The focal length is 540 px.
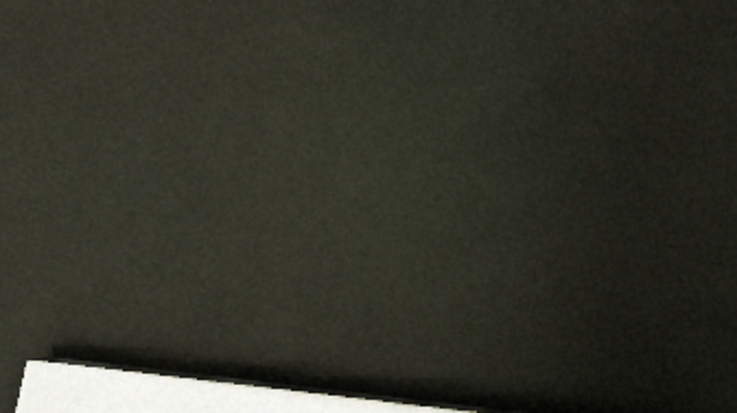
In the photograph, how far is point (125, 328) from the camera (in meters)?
0.197

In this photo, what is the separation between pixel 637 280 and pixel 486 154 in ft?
0.199

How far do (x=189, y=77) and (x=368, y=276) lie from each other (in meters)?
0.090

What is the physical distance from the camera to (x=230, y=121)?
0.634 ft

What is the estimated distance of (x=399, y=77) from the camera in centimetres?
17.7

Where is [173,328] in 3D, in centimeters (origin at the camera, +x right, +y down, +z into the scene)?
(-5.5, 3.7, 19.2)

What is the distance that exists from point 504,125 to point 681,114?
56mm

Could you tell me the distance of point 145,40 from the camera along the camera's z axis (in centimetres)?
20.6

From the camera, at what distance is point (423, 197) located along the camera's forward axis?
0.171 m

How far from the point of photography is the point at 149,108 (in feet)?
0.664

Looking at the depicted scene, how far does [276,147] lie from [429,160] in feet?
0.164

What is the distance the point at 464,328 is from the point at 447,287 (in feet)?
0.044

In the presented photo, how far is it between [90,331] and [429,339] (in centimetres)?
10.6

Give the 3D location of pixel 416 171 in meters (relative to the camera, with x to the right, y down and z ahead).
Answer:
(0.018, -0.012, 0.172)

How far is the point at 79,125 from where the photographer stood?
0.209 m

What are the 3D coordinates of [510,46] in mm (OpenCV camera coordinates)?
(47, -52, 166)

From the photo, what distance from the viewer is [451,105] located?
0.171 metres

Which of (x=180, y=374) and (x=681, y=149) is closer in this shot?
(x=681, y=149)

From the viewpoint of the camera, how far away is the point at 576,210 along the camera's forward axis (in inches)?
6.11
